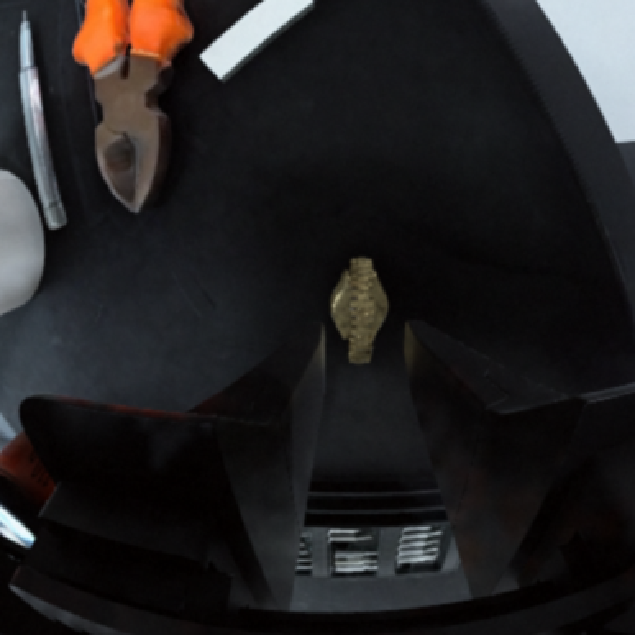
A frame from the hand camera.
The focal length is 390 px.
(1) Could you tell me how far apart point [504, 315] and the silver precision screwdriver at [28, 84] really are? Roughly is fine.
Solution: 0.22 m
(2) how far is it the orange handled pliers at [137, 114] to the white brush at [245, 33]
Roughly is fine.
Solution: 0.05 m
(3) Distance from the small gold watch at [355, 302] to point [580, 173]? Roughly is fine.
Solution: 0.10 m
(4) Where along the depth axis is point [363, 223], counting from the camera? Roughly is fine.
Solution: 0.13 m
